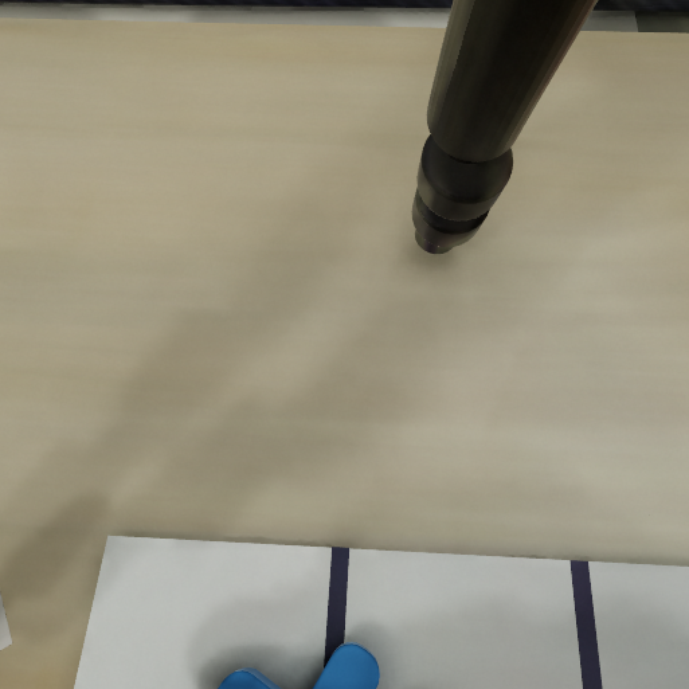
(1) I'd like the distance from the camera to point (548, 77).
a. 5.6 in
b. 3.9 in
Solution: b
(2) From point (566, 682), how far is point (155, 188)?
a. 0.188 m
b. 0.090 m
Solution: a
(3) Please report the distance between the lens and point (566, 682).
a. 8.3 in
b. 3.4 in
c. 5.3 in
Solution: c
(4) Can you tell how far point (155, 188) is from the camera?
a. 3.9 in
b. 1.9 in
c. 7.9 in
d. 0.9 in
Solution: c
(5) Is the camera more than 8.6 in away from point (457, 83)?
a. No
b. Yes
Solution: a
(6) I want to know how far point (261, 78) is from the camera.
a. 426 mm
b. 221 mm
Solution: b
